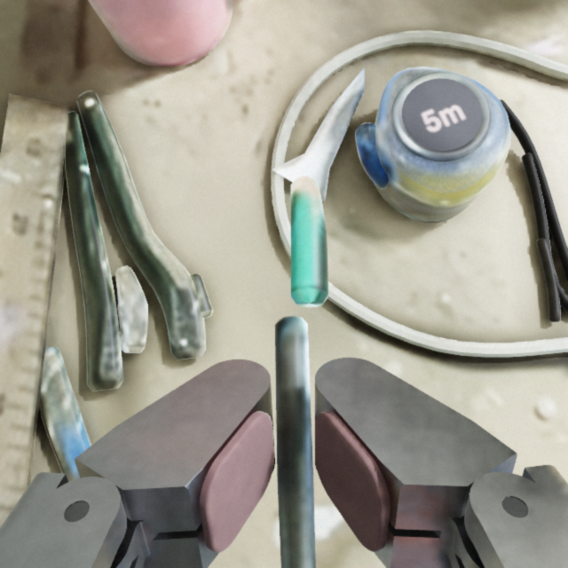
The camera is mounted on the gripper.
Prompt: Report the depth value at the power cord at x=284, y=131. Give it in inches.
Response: Around 11.7 inches.

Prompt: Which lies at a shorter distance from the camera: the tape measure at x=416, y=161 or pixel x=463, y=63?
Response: The tape measure at x=416, y=161, it seems.

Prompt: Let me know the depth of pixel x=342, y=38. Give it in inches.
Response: The camera is 12.4 inches from pixel x=342, y=38.

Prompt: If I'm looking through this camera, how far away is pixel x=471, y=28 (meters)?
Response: Maybe 0.311 meters.

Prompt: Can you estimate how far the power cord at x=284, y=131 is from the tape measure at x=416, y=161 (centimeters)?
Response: approx 8.6 centimeters

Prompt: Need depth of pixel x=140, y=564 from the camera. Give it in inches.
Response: I'd estimate 4.4 inches.

